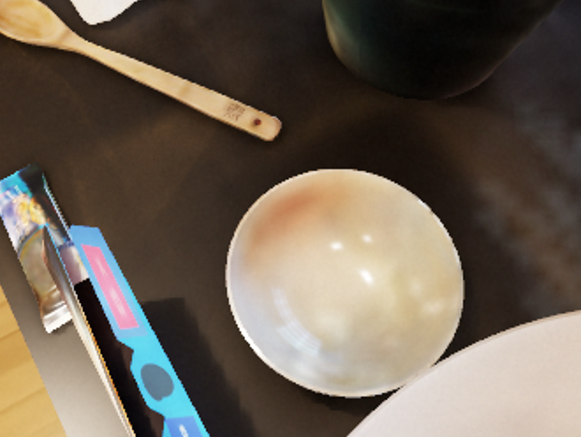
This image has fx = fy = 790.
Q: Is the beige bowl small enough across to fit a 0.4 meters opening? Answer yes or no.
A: yes
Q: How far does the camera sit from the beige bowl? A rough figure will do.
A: The picture puts the beige bowl at a depth of 0.61 meters.
